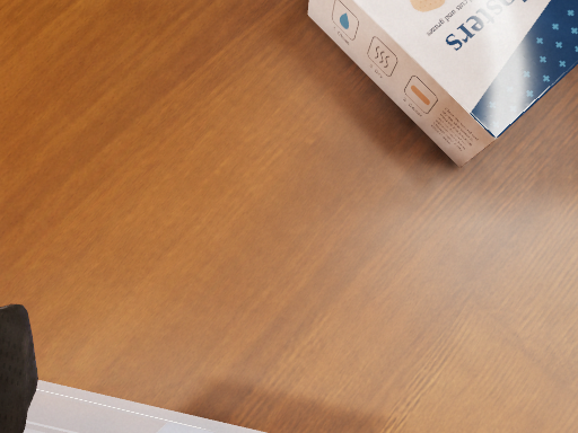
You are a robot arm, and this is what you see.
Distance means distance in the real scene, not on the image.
Length of the straight line joining the spot at pixel (336, 336) and the spot at pixel (576, 281)? ~11.2 cm.
depth from camera for the spot at pixel (253, 190) ~22.5 cm.
Estimate depth: the spot at pixel (231, 90). ~23.4 cm.
